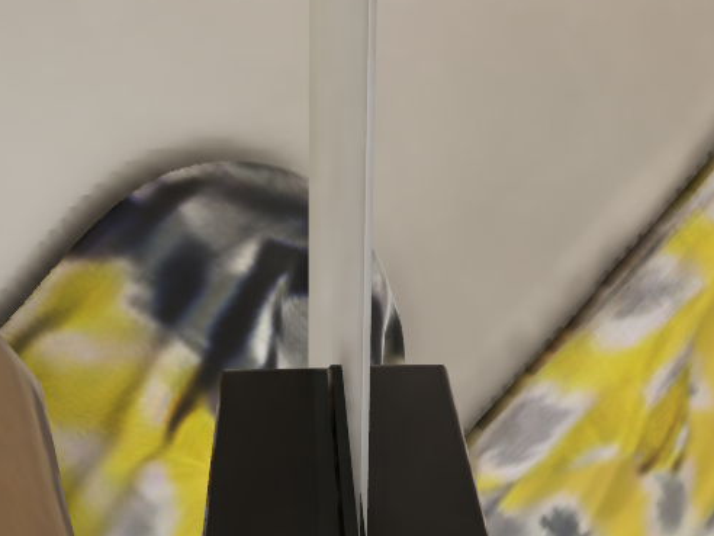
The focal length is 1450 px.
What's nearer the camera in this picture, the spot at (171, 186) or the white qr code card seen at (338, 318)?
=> The white qr code card seen at (338, 318)
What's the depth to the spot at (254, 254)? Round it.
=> ~42 centimeters
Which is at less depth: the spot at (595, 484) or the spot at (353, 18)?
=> The spot at (353, 18)
